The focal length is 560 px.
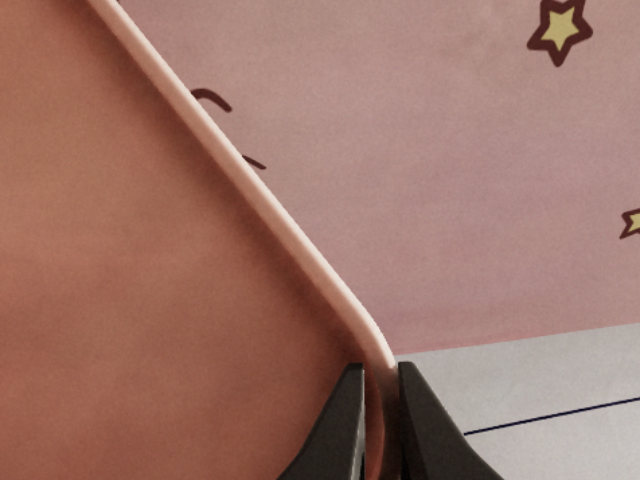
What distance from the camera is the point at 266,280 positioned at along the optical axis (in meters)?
0.126

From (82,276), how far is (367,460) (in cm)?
7.8

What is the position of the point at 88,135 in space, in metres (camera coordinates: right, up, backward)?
(-0.054, 0.025, -0.139)

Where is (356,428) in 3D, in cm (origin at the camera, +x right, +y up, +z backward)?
(0.5, -2.7, -8.2)

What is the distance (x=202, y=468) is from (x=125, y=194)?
64 millimetres

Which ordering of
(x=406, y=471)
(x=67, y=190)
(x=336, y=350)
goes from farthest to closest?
(x=67, y=190), (x=336, y=350), (x=406, y=471)

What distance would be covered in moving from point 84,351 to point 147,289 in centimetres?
2.2

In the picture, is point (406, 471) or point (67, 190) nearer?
point (406, 471)

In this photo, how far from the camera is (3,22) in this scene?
0.482ft

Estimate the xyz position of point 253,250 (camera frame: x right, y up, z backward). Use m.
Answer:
(-0.014, -0.002, -0.126)

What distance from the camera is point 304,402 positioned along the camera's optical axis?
12.3cm

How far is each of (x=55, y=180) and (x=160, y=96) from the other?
34 mm

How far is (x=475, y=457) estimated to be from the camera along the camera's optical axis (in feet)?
0.235

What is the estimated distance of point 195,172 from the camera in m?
0.131

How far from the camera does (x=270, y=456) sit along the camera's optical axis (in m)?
0.125

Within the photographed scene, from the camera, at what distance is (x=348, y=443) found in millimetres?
78

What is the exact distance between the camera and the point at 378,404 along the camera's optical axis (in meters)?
0.116

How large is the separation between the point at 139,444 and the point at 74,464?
0.059 feet

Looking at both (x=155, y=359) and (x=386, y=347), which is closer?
(x=386, y=347)

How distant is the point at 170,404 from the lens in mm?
133

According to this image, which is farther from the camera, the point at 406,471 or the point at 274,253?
the point at 274,253

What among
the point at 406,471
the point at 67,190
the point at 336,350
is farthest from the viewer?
the point at 67,190
